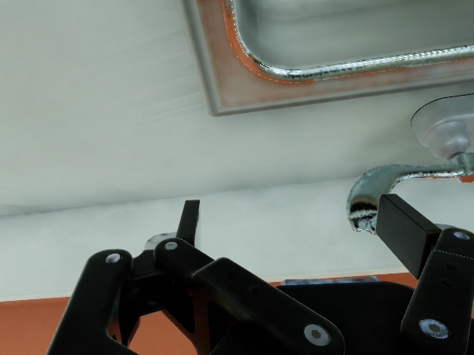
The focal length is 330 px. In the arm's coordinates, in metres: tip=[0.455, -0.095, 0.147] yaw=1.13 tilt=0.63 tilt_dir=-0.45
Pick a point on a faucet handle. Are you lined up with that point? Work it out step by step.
Faucet handle: pixel (367, 202)
Where the gripper would land, going straight down: (255, 16)
Gap right in the image: about 0.071 m
Gap up in the image: about -0.053 m
Image right, in the arm's axes = (cos(yaw), sin(yaw)) = (cos(1.13), sin(1.13)) = (0.427, 0.904)
Image up, in the arm's axes = (-sin(yaw), cos(yaw)) = (-0.904, 0.427)
Move = gap right * image right + gap up * image up = 0.071 * (0.427, 0.904) + (-0.053) * (-0.904, 0.427) = (0.078, 0.042) m
Goal = tip + move = (0.455, -0.095) + (0.078, 0.042) = (0.533, -0.053) m
Length of the move = sqrt(0.078^2 + 0.042^2) = 0.089 m
Lined up (within 0.02 m)? 0.089 >= 0.02, so no
